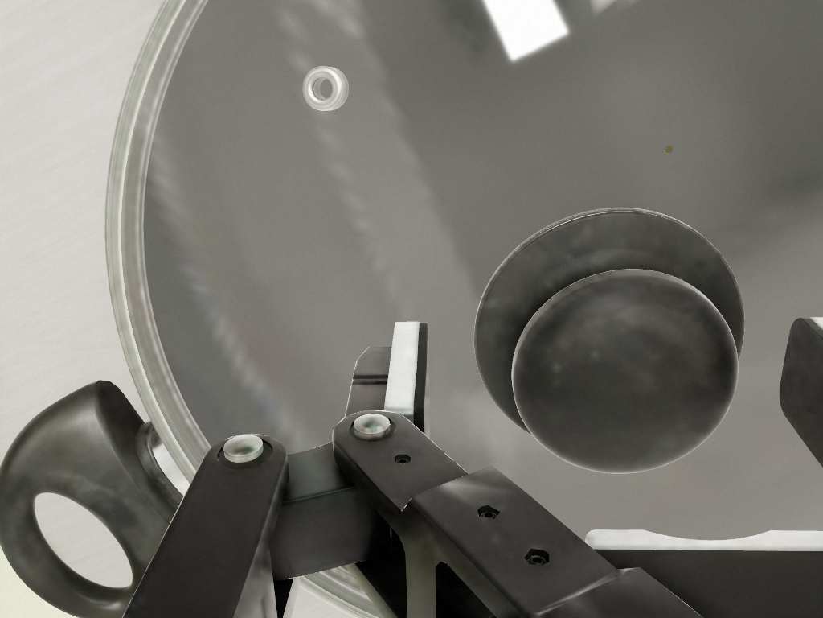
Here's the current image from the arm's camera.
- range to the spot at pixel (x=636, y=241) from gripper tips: 0.023 m
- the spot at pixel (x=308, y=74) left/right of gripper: left
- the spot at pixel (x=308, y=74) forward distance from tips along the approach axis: 0.021 m
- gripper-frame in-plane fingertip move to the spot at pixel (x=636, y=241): right: 0.008 m; up: 0.020 m
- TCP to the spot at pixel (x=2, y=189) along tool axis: 0.144 m
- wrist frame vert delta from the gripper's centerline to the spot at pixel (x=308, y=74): up: 0.052 m
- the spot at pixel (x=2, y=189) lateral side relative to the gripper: left
